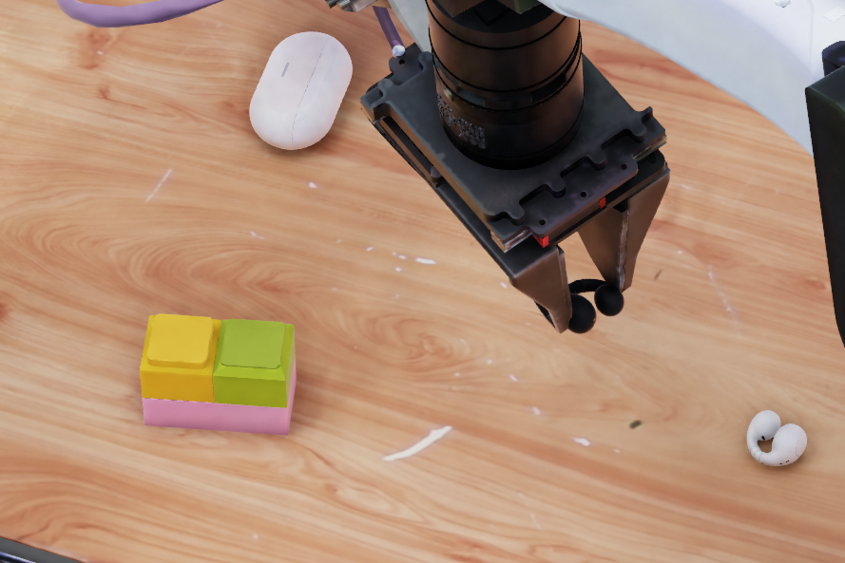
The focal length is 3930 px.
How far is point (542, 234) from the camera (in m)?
1.52
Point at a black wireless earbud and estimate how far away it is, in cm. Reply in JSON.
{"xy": [604, 297], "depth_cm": 160.0}
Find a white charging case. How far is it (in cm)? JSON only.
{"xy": [278, 100], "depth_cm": 183.0}
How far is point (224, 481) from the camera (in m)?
1.71
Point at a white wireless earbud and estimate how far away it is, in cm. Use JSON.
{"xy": [789, 443], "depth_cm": 170.1}
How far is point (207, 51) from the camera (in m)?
1.89
